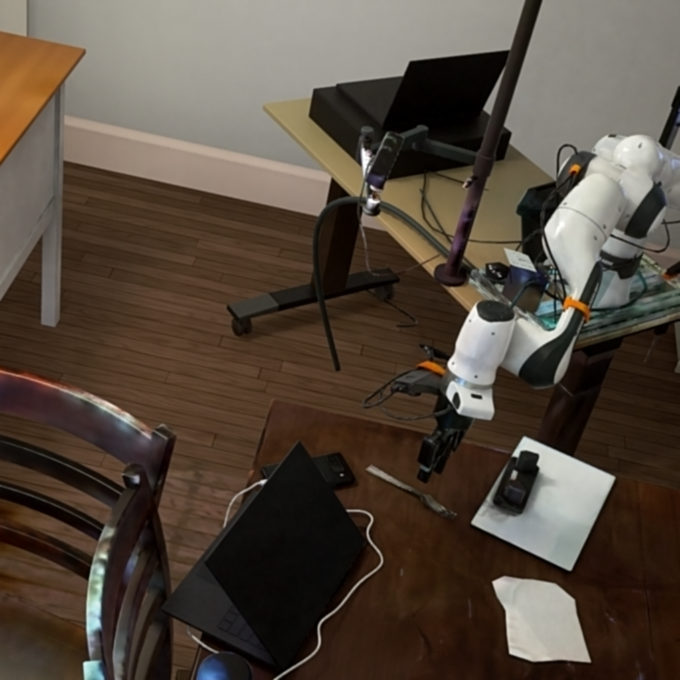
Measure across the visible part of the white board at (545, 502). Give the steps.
True size ≈ 19.9 cm
Opposite edges: (497, 479), (592, 525)
Size in pixels = √((592 - 497)² + (525 - 479)²) = 106 px
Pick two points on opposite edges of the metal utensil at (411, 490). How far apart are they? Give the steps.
True size ≈ 18.8 cm
Opposite edges: (369, 465), (452, 515)
Size in pixels = √((452 - 369)² + (515 - 465)²) = 97 px
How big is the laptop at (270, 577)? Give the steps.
True size ≈ 32.9 cm
Opposite edges: (220, 641), (336, 495)
Size in pixels = √((336 - 220)² + (641 - 495)²) = 186 px
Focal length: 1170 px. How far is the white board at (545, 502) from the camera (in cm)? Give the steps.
Depth = focal length × true size / size in pixels = 1170 × 19.9 / 106 = 219.7 cm
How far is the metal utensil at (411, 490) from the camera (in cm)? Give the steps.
Depth = focal length × true size / size in pixels = 1170 × 18.8 / 97 = 226.8 cm
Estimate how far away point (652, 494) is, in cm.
233.3
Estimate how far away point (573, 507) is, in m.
2.256
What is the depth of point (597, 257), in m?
2.131
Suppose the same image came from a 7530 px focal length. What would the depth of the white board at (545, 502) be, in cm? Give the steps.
Depth = focal length × true size / size in pixels = 7530 × 19.9 / 106 = 1413.7 cm
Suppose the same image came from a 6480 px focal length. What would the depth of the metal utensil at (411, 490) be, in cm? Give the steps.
Depth = focal length × true size / size in pixels = 6480 × 18.8 / 97 = 1255.9 cm
